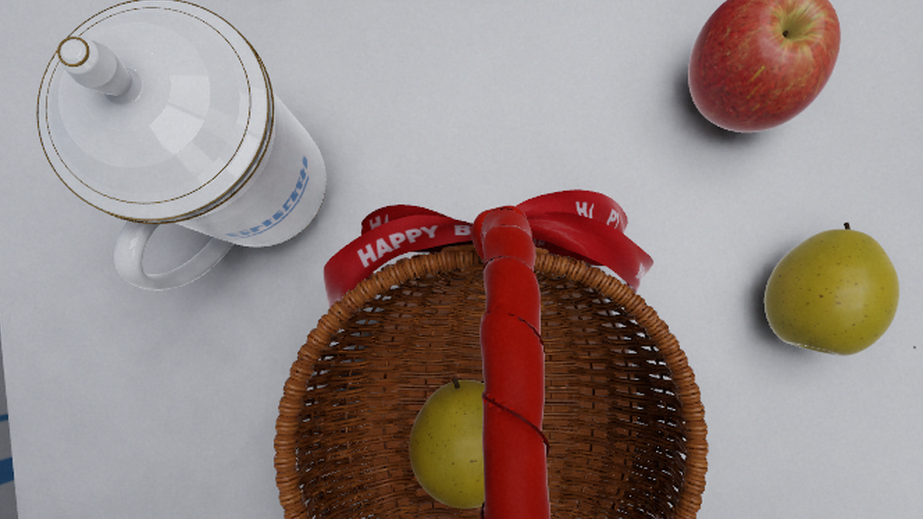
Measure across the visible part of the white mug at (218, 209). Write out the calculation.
Actual size ≈ 10.2 cm
Opposite edges: (160, 290), (290, 112)
Size in the image = sqrt((290 - 160)^2 + (290 - 112)^2) = 220 px
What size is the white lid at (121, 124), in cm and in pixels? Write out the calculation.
Actual size ≈ 9.0 cm
Opposite edges: (48, 161), (256, 57)
Size in the image = sqrt((256 - 48)^2 + (161 - 57)^2) = 233 px
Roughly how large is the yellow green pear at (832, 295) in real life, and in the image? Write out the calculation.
Actual size ≈ 6.2 cm
Opposite edges: (798, 245), (867, 348)
Size in the image = sqrt((867 - 798)^2 + (348 - 245)^2) = 124 px
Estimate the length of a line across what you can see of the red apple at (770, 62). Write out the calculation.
Actual size ≈ 6.8 cm
Opposite edges: (717, 9), (811, 103)
Size in the image = sqrt((811 - 717)^2 + (103 - 9)^2) = 133 px
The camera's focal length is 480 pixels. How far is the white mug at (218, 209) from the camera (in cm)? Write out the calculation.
Depth = focal length * actual size / size in the image = 480 * 10.2 / 220 = 22.3 cm
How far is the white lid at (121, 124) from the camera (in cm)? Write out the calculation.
Depth = focal length * actual size / size in the image = 480 * 9.0 / 233 = 18.5 cm
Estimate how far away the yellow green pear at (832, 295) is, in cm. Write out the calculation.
Depth = focal length * actual size / size in the image = 480 * 6.2 / 124 = 24.0 cm
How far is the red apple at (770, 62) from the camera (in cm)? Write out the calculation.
Depth = focal length * actual size / size in the image = 480 * 6.8 / 133 = 24.5 cm
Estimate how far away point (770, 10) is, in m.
0.231
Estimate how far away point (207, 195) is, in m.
0.188
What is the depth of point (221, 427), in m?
0.282
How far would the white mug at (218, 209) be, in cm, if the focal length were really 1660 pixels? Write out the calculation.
Depth = focal length * actual size / size in the image = 1660 * 10.2 / 220 = 77.0 cm
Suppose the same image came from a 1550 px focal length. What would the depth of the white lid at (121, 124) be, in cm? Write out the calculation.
Depth = focal length * actual size / size in the image = 1550 * 9.0 / 233 = 59.9 cm
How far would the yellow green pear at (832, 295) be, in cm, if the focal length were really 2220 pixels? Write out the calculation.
Depth = focal length * actual size / size in the image = 2220 * 6.2 / 124 = 111.0 cm
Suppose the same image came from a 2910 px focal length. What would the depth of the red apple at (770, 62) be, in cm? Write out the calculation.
Depth = focal length * actual size / size in the image = 2910 * 6.8 / 133 = 148.8 cm
